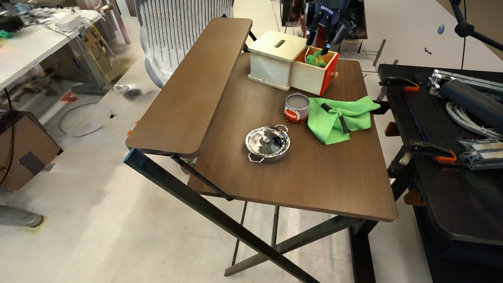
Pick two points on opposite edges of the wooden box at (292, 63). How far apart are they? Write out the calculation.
True size ≈ 27.4 cm
Edges: (250, 53), (337, 74)
Apparent size = √((337 − 250)² + (74 − 53)²) = 89 px
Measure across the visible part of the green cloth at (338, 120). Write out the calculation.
True size ≈ 17.0 cm
Edges: (308, 121), (370, 119)
Apparent size = √((370 − 308)² + (121 − 119)²) = 62 px
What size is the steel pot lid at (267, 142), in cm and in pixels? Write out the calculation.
True size ≈ 9.8 cm
Edges: (245, 142), (286, 142)
Apparent size = 286 − 245 = 41 px
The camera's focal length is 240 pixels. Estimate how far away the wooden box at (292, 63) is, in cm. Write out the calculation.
Depth = focal length × true size / apparent size = 240 × 27.4 / 89 = 73.9 cm
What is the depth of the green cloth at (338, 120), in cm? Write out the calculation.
Depth = focal length × true size / apparent size = 240 × 17.0 / 62 = 65.8 cm
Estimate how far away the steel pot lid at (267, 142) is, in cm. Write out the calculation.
Depth = focal length × true size / apparent size = 240 × 9.8 / 41 = 57.4 cm
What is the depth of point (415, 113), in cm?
64.0
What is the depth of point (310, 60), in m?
0.706
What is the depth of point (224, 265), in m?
1.076
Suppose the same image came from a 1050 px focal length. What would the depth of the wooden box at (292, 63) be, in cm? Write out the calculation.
Depth = focal length × true size / apparent size = 1050 × 27.4 / 89 = 323.3 cm
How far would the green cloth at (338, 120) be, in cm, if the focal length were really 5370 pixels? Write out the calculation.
Depth = focal length × true size / apparent size = 5370 × 17.0 / 62 = 1472.4 cm
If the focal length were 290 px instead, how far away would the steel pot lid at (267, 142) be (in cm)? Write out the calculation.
Depth = focal length × true size / apparent size = 290 × 9.8 / 41 = 69.3 cm
